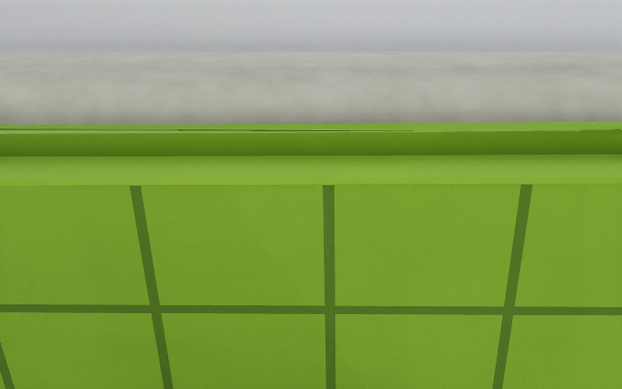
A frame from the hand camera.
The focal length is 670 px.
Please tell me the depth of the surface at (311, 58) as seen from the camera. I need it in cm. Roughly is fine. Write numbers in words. eight centimetres
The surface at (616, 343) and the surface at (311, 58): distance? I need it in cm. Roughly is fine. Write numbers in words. five centimetres
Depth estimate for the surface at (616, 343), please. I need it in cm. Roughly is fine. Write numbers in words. six centimetres
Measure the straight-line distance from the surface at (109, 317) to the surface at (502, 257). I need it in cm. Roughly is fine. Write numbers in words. four centimetres
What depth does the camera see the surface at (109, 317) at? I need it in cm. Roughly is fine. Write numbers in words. six centimetres
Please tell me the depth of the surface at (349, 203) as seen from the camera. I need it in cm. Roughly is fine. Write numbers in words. six centimetres
